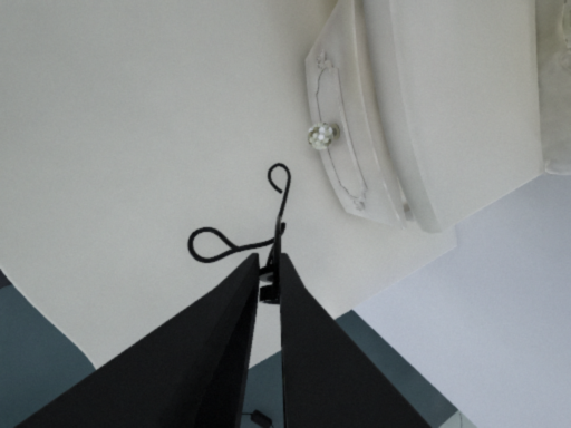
Find the distance between pixel (414,156) and the camera. In millimeters, please.
115 millimetres
What's the range from the camera to pixel (514,115)? In millimeters, please.
142 millimetres
Distance from camera to pixel (434,135): does it exceed 300 millimetres? (Y/N)
N
